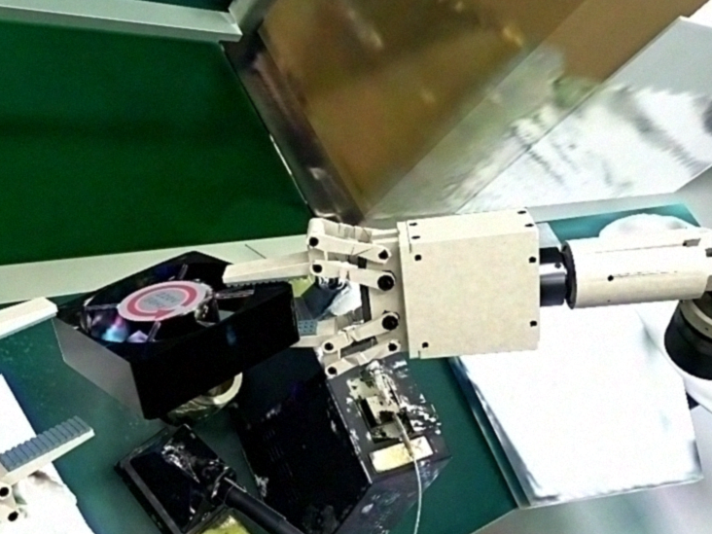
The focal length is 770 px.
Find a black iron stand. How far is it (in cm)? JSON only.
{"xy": [185, 492], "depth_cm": 72.6}
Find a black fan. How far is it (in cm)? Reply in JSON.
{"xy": [174, 312], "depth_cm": 47.8}
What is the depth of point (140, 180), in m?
1.016
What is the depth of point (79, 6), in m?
1.108
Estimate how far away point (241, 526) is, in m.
0.775
